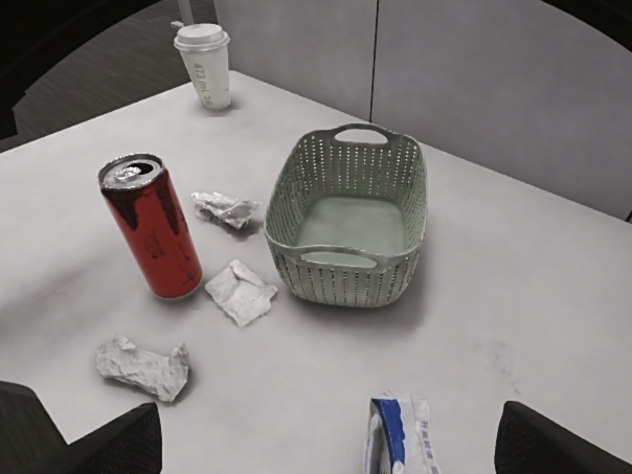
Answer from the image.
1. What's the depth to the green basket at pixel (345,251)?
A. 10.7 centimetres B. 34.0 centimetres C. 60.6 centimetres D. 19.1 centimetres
B. 34.0 centimetres
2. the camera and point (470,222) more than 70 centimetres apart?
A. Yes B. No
B. No
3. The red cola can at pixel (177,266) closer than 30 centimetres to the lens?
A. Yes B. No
B. No
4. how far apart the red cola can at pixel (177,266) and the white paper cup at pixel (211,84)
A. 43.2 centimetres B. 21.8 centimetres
A. 43.2 centimetres
